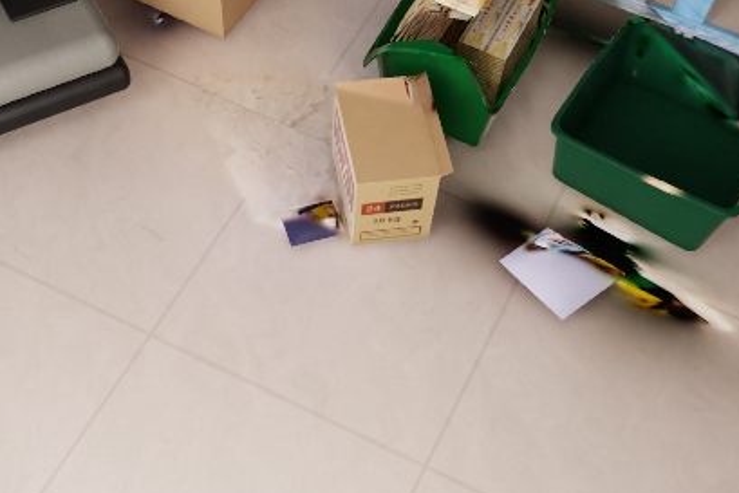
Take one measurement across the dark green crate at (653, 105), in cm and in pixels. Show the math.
Actual size ~ 44.9 cm
Opposite edges: (625, 218), (720, 46)
Size in pixels = sqrt((720 - 625)**2 + (218 - 46)**2) = 196 px
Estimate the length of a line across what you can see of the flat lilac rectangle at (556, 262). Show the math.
Actual size ~ 18.2 cm
Opposite edges: (531, 239), (594, 297)
Size in pixels = sqrt((594 - 531)**2 + (297 - 239)**2) = 86 px
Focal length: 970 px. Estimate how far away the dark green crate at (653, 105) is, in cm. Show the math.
Depth = focal length * actual size / size in pixels = 970 * 44.9 / 196 = 222.2 cm
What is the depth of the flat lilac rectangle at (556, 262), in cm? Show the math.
Depth = focal length * actual size / size in pixels = 970 * 18.2 / 86 = 205.3 cm
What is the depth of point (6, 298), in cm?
196.9
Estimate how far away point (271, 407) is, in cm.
189.2
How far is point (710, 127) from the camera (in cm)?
226.5
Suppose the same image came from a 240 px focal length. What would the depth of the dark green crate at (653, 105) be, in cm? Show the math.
Depth = focal length * actual size / size in pixels = 240 * 44.9 / 196 = 55.0 cm
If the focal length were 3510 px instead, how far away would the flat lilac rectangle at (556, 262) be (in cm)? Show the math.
Depth = focal length * actual size / size in pixels = 3510 * 18.2 / 86 = 742.8 cm
